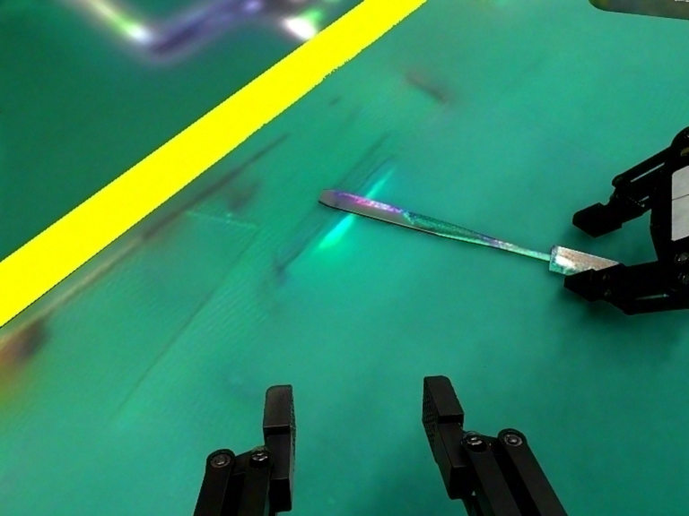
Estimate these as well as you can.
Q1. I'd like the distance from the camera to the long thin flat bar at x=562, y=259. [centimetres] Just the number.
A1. 29.2

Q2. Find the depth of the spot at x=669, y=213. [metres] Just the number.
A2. 0.229

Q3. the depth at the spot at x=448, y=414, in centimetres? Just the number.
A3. 14.3

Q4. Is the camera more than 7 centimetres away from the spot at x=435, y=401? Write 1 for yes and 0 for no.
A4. 1

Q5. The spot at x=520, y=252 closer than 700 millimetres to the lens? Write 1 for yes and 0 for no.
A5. 1

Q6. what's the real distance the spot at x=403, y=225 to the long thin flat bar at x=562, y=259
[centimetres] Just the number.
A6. 9.4

